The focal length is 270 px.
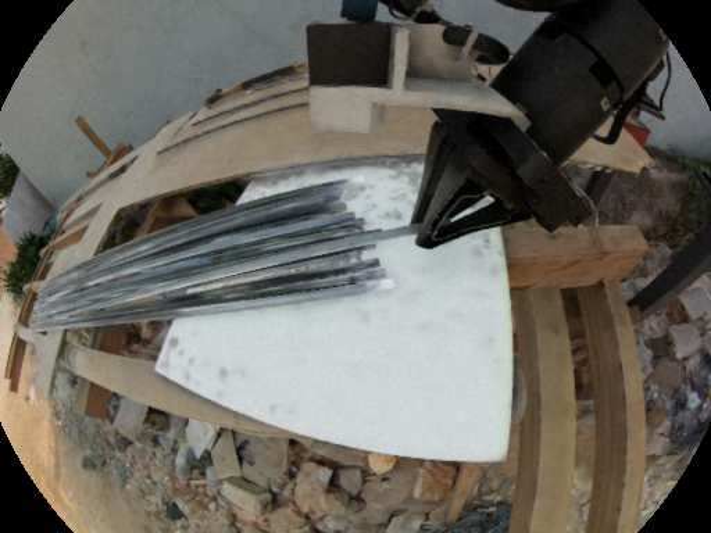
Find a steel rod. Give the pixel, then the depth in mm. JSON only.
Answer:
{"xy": [325, 246], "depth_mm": 181}

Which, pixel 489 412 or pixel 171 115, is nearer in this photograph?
pixel 489 412

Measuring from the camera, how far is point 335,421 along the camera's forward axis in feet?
0.468

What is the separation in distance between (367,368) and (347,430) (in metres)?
0.041

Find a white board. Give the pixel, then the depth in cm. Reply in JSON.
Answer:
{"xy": [360, 387], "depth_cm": 15.2}

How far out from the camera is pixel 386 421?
0.449ft

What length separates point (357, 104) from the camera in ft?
0.286

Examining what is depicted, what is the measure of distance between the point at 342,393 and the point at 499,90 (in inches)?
7.33

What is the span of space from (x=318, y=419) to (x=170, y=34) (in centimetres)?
165.0

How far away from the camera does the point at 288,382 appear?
0.535 ft

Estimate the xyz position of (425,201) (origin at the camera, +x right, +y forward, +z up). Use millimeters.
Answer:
(44, 160, 40)

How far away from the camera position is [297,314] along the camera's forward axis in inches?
7.59

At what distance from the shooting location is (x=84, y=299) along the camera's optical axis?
11.02 inches

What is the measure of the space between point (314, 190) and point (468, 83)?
0.637 ft

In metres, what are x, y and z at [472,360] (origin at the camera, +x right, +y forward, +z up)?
(0.072, 0.146, -0.058)

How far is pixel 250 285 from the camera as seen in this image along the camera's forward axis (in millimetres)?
212

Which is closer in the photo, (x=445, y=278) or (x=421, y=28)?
(x=421, y=28)

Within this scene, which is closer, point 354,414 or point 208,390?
point 354,414

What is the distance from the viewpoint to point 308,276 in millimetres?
205
